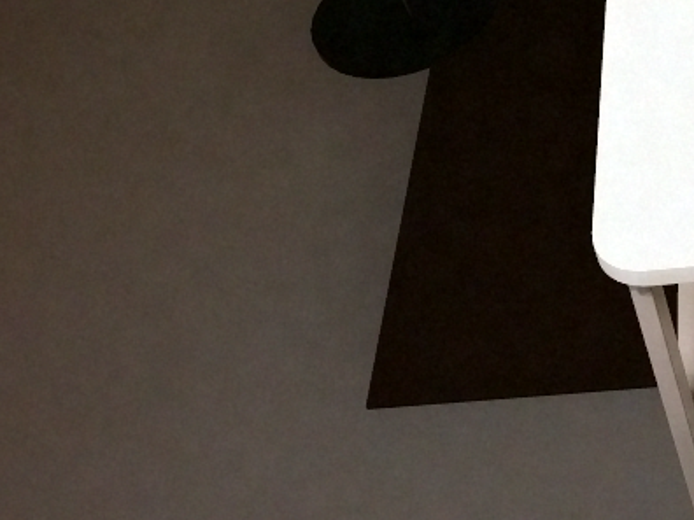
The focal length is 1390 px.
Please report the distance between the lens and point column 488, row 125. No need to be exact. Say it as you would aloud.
One hundred sixty-two centimetres
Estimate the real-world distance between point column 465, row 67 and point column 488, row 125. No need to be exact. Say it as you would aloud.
Twelve centimetres
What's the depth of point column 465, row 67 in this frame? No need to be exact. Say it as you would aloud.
One hundred seventy centimetres
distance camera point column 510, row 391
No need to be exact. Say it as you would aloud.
One hundred thirty-five centimetres
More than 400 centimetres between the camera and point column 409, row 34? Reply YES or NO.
NO
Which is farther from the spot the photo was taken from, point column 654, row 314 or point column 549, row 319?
Point column 549, row 319
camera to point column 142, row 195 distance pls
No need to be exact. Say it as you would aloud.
One hundred seventy-five centimetres
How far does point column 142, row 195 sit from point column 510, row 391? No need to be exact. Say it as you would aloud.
Sixty-one centimetres
